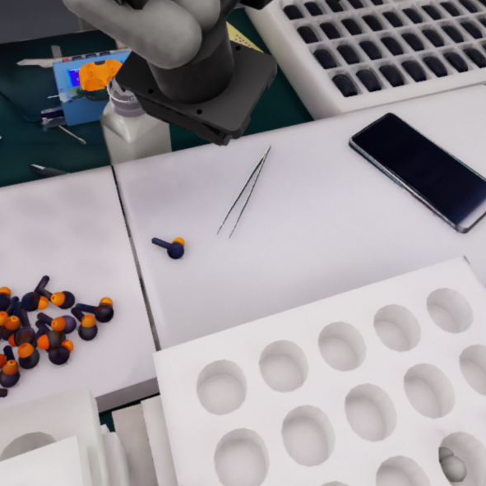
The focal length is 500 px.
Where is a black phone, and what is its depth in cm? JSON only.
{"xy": [384, 135], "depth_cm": 58.2}
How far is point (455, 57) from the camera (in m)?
0.691
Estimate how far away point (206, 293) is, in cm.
45.4
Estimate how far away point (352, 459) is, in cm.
30.7
